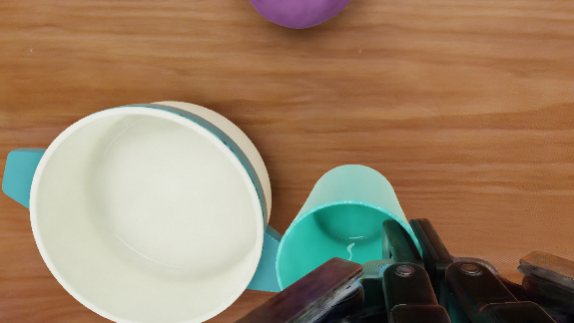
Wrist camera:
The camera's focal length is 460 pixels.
Next, the distance between the white pot at column 153, row 250 and the point at column 544, row 237. Report lengths in cm.
25.4 cm
The point at column 521, row 20 further away than the white pot at column 153, row 250? Yes or no?
No
Let me know the depth of the point at column 239, row 228. Report lengths in cm.
29.8 cm
In this picture, how far from the camera is the point at column 161, row 9? Report lengths in cm.
27.3 cm
Do you think the point at column 195, row 149 or the point at column 427, row 317 is closer to the camera?
The point at column 427, row 317
